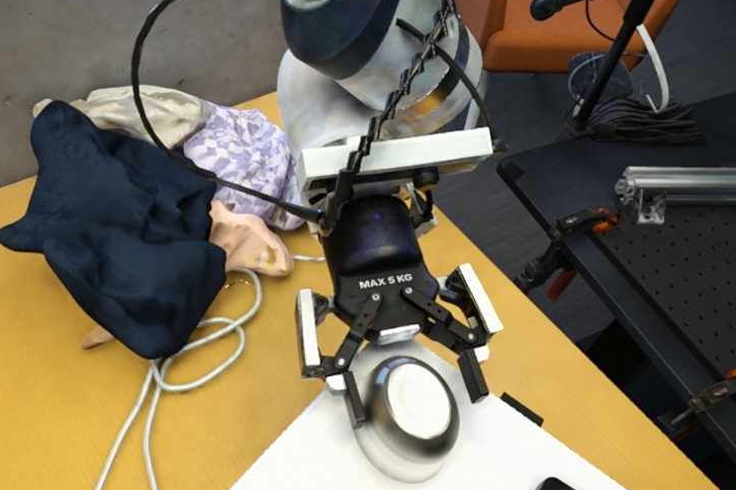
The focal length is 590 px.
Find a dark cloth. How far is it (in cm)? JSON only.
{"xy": [150, 290], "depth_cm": 57.0}
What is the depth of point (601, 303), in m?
1.669
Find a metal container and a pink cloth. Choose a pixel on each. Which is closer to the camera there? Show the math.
Metal container: pixel (410, 449), depth ≈ 38.9 cm
Pink cloth: pixel (244, 249), depth ≈ 68.1 cm
Compare the depths: 38.9 < 68.1
Closer: metal container
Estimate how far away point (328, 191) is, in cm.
40.3
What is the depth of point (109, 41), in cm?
69.2
